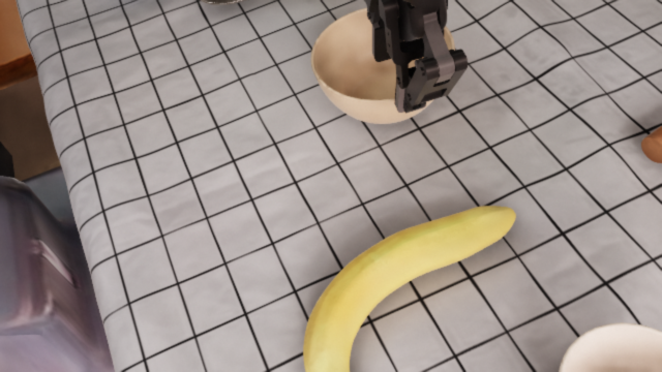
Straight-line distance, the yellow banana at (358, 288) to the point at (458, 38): 30 cm.
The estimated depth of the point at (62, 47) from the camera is 68 cm.
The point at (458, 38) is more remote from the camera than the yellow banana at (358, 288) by 18 cm.
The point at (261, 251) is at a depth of 49 cm.
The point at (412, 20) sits 35 cm from the camera.
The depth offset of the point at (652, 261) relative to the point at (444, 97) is -12 cm.
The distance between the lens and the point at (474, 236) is 44 cm.
